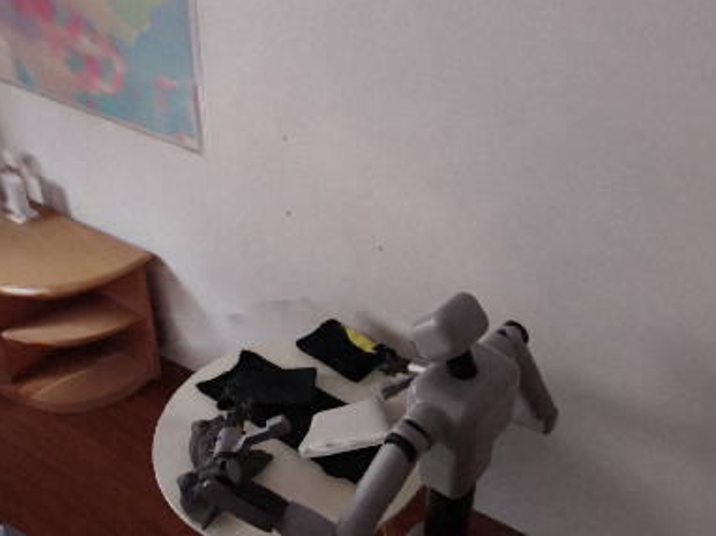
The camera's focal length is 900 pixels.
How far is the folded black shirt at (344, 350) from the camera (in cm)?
303.0
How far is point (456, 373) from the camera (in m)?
2.152
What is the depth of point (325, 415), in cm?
265.3
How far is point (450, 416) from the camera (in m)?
2.096
